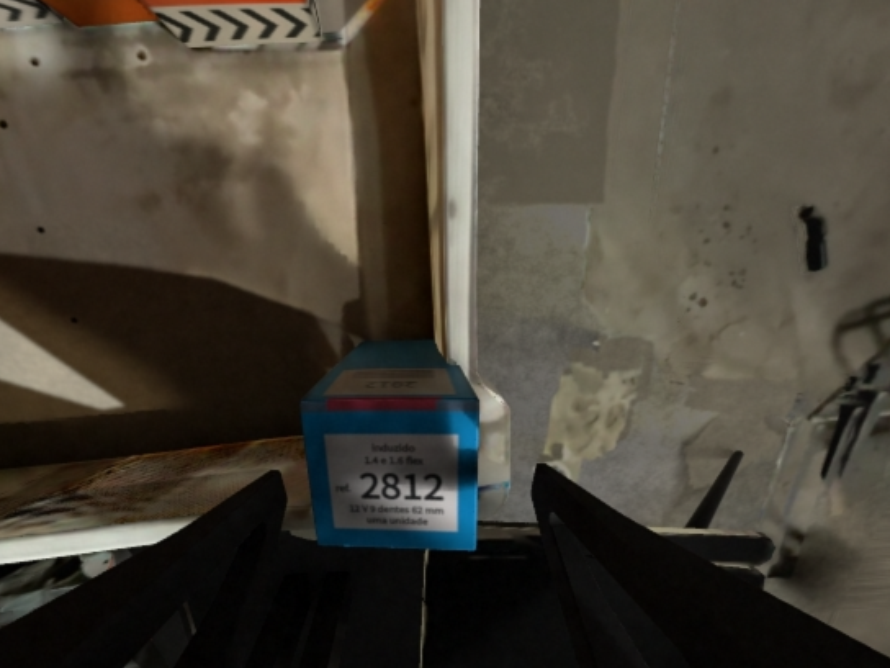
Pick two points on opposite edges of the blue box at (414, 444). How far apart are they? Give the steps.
Real size ≈ 6.2 cm
Endpoints: (304, 444), (478, 444)
Size in pixels = 478 − 304 = 174 px
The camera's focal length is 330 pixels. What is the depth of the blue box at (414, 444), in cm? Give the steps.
Distance = focal length × real size / size in pixels = 330 × 6.2 / 174 = 11.8 cm
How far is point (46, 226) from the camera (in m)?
0.21
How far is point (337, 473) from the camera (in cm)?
12.0
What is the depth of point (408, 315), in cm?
23.3
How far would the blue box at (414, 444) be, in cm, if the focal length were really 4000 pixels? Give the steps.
Distance = focal length × real size / size in pixels = 4000 × 6.2 / 174 = 142.5 cm
